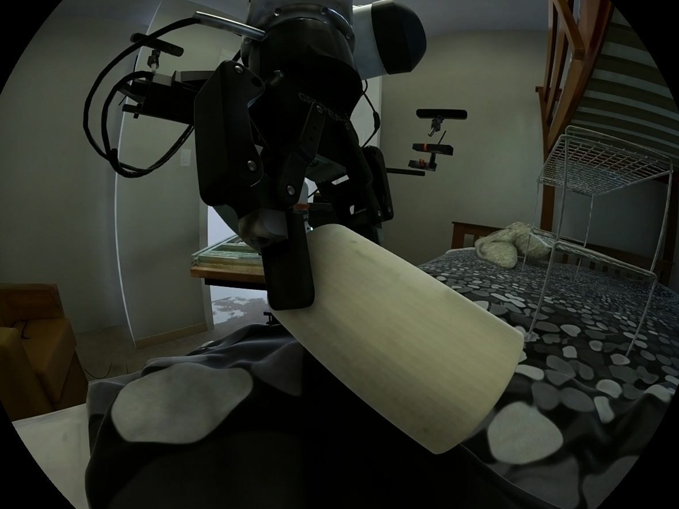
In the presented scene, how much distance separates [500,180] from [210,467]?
1.822 meters

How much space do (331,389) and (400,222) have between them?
6.020 feet

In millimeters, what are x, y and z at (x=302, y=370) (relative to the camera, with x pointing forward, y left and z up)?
(172, 26, -85)

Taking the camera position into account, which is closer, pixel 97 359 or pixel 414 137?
pixel 97 359

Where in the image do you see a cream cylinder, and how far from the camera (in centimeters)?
[443, 371], 6.9 centimeters

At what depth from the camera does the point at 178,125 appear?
1.237 metres

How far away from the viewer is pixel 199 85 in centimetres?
14.0

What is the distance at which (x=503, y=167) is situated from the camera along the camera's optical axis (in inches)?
53.73

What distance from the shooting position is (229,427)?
0.351ft

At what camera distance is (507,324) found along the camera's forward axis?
81 millimetres

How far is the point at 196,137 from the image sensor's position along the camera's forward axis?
3.41 inches

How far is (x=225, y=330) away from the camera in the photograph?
1.724 metres

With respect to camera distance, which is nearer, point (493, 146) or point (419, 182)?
point (493, 146)

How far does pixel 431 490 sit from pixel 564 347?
0.387 meters

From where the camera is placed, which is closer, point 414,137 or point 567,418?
point 567,418

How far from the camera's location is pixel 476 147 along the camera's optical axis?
4.764 ft

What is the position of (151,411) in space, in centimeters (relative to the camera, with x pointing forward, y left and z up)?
(11.4, 12.4, -10.6)

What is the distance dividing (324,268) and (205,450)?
0.114 meters

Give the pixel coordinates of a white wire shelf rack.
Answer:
[560, 243]
